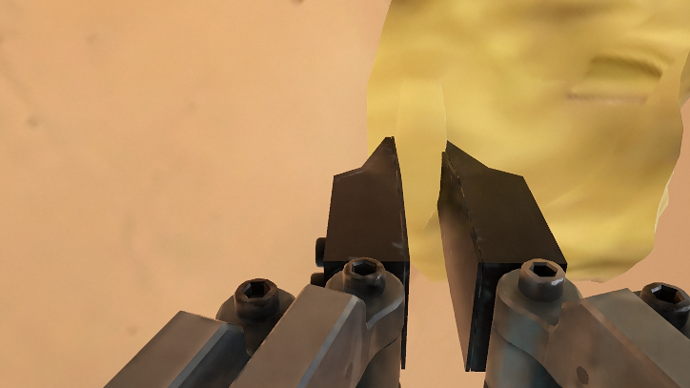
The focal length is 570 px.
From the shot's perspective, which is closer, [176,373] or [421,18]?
[176,373]

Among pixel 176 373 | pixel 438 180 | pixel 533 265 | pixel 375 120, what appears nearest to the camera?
pixel 176 373

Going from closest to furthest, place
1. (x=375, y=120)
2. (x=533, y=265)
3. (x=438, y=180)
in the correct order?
(x=533, y=265) < (x=438, y=180) < (x=375, y=120)

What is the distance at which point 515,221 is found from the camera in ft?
0.284

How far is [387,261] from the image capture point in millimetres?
78

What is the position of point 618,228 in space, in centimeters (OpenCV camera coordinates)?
(7.4, 0.9, 15.5)

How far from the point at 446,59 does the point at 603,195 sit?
0.056 meters

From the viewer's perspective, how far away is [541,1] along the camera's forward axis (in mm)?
140

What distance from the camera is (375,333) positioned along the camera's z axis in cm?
6.7

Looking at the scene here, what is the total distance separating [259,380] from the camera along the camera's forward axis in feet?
0.160

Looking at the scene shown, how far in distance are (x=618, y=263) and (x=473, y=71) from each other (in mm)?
76

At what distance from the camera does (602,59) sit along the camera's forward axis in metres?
0.142

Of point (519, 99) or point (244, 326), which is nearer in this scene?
point (244, 326)

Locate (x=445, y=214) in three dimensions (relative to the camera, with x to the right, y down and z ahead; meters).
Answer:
(0.019, 0.004, 0.111)

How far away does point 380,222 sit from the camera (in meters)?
0.087

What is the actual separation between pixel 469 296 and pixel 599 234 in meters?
0.088

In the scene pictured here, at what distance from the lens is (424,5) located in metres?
0.138

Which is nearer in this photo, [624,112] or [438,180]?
[438,180]

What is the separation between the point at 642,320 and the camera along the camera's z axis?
0.055 metres

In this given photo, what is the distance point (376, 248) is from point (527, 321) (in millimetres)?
23

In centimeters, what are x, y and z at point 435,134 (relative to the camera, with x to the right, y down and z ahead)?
(1.8, -1.2, 11.6)

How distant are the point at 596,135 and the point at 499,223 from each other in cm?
6.8

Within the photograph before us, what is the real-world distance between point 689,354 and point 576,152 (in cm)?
9.3
